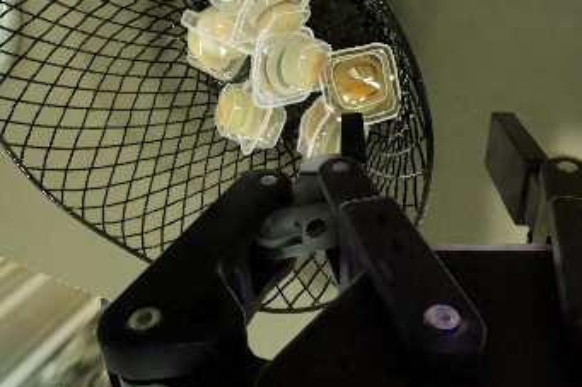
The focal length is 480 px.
With respect to the gripper tips, the lateral displacement of the packaged food at column 287, row 65 is 5.5 cm to the left.
The along-axis distance from the fingertips to the packaged food at column 287, row 65 works out to 7.1 cm.
